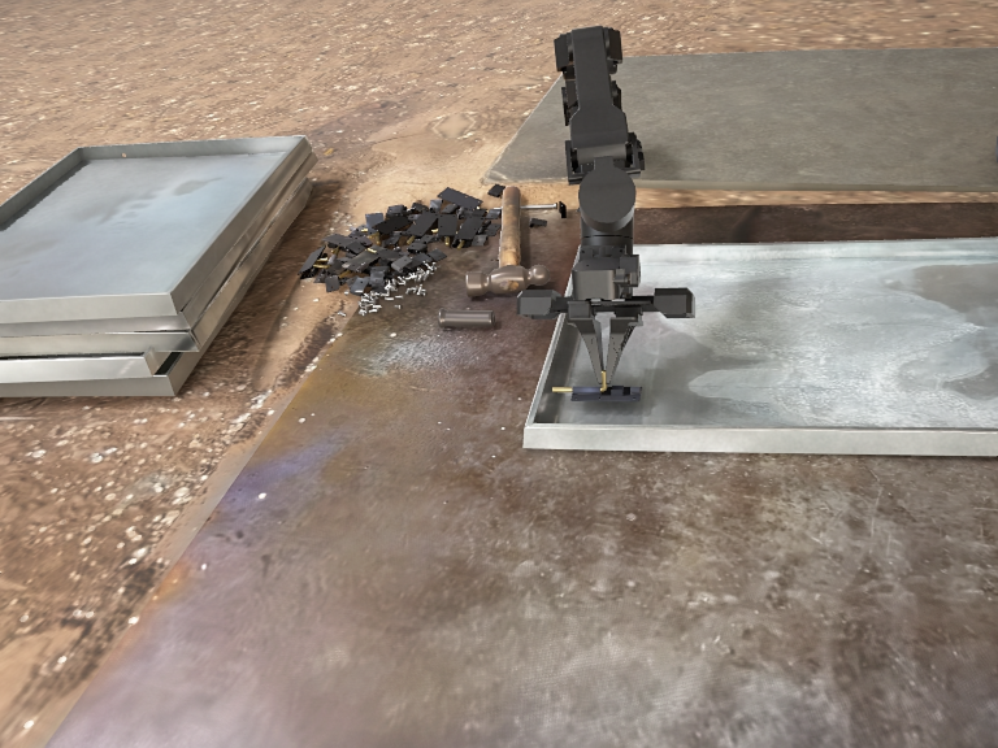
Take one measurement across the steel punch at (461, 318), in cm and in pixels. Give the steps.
True span ≈ 7.3 cm
Opposite edges: (438, 318), (495, 318)
Apparent span = 495 − 438 = 57 px
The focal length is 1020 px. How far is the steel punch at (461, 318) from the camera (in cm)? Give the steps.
Distance = focal length × true span / apparent span = 1020 × 7.3 / 57 = 130.6 cm
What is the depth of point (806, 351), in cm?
115.3
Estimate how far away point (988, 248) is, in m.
1.270
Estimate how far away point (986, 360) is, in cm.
109.3
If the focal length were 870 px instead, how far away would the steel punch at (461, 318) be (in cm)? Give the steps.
Distance = focal length × true span / apparent span = 870 × 7.3 / 57 = 111.4 cm
